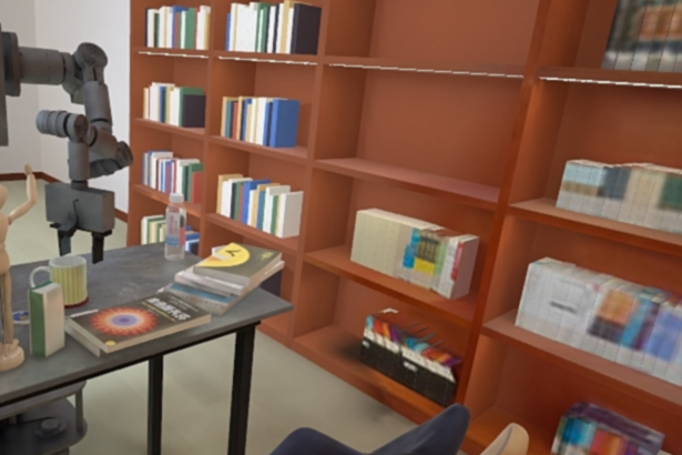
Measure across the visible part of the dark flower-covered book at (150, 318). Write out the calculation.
Actual span ~ 24.6 cm
Edge pixels: (83, 335), (198, 306)
Span in pixels = sqrt((198 - 83)**2 + (335 - 306)**2) = 119 px
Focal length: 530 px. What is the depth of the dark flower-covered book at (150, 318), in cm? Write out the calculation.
Distance from the camera = focal length * actual span / span in pixels = 530 * 24.6 / 119 = 109.6 cm
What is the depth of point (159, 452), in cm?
183.5
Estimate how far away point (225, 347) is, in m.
2.61
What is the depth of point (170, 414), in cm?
207.1
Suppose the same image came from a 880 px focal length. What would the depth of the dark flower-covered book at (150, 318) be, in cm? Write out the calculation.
Distance from the camera = focal length * actual span / span in pixels = 880 * 24.6 / 119 = 181.9 cm
